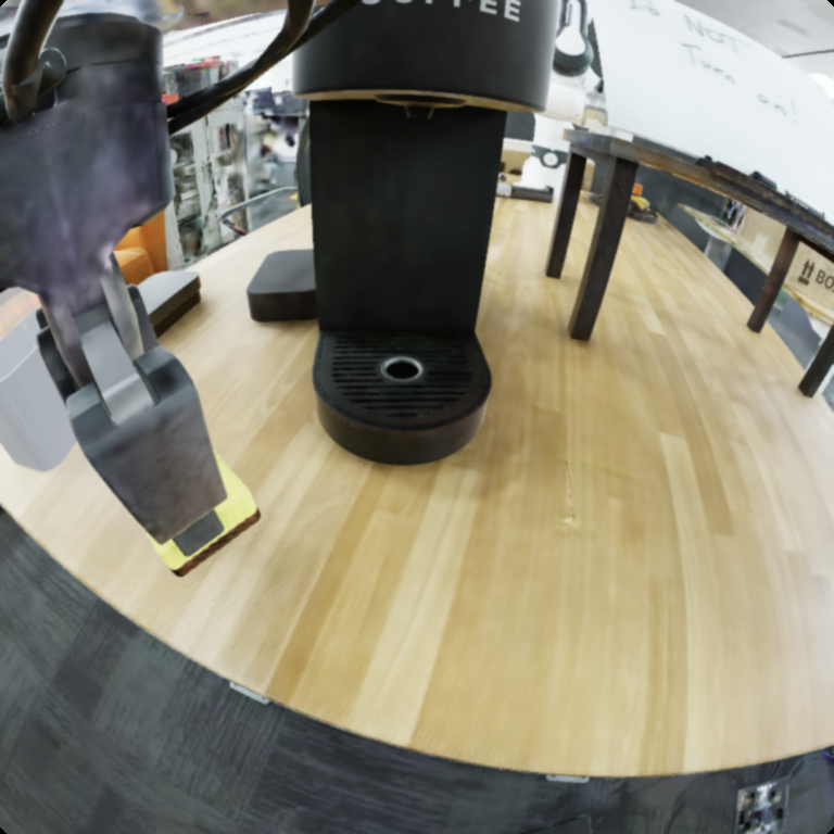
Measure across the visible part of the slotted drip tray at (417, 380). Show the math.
Actual size ≈ 10.8 cm
Endpoints: (318, 380), (485, 380)
Size in the image = 485 − 318 = 167 px
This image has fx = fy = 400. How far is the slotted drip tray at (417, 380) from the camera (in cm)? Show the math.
Depth = focal length × actual size / size in the image = 400 × 10.8 / 167 = 25.9 cm
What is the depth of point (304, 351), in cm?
32.5
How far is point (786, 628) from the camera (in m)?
0.153
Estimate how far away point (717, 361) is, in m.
0.379
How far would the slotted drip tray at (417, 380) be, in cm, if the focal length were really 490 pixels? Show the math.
Depth = focal length × actual size / size in the image = 490 × 10.8 / 167 = 31.7 cm
